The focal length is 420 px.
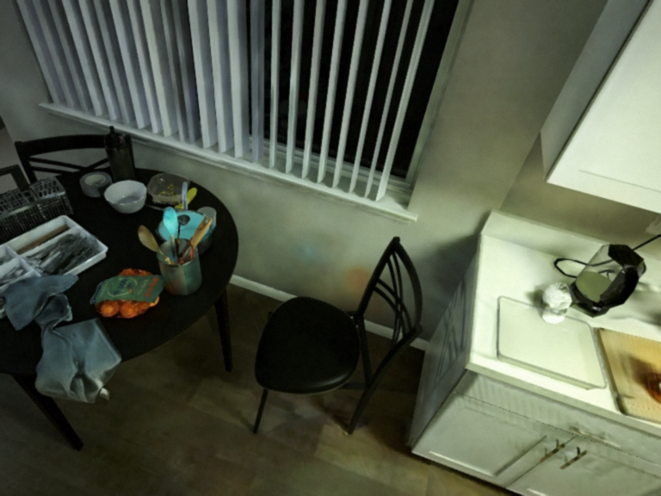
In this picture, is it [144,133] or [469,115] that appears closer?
[469,115]

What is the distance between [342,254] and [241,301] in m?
0.726

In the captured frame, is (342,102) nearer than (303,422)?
Yes

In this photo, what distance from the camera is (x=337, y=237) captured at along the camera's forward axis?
1989 mm

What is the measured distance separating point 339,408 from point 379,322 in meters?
0.519

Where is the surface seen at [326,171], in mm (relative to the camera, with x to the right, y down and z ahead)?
(-18, -348, 1901)

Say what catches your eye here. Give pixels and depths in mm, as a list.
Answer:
- white cutlery tray (38, 232): 1582 mm
- chair (330, 355): 1693 mm
- metal utensil holder (189, 281): 1455 mm
- clear plastic container (169, 182): 1905 mm
- light blue towel (66, 376): 1226 mm

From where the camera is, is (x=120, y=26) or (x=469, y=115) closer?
(x=469, y=115)

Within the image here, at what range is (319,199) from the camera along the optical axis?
1.874m

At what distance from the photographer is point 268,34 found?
63.07 inches

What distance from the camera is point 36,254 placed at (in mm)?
1508

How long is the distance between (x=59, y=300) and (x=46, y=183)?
55.3cm

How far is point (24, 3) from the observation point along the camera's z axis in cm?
173.2

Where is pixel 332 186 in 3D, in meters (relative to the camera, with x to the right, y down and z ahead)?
(0.009, -0.265, 1.791)

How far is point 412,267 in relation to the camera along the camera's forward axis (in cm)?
155.6

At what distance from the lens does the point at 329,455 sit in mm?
1860

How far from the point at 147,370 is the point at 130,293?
819 mm

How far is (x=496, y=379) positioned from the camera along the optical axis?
1.294 metres
